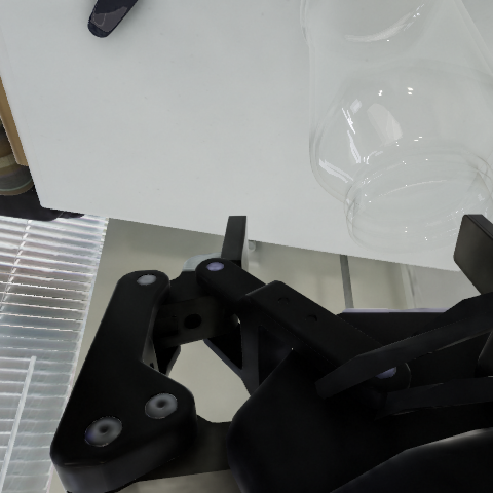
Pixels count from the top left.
In the left-right direction, how far is the surface at (x=141, y=194) from the fingers, in cm? Format: JSON Positive means right.
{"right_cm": -17.4}
In the left-right direction, how far is the surface at (x=35, y=2) from the fingers, in cm? Format: JSON Positive means right.
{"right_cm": -17.9}
In the left-right direction, how far is the surface at (x=143, y=155) from the fingers, in cm? Format: JSON Positive means right.
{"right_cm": -15.3}
Figure out if the end effector must move up or down in its own image frame to point at the surface at (x=35, y=2). Format: JSON
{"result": "up"}
What forward advance puts the fingertips level with the surface at (x=143, y=155), in cm? Format: JSON
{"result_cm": 22.0}
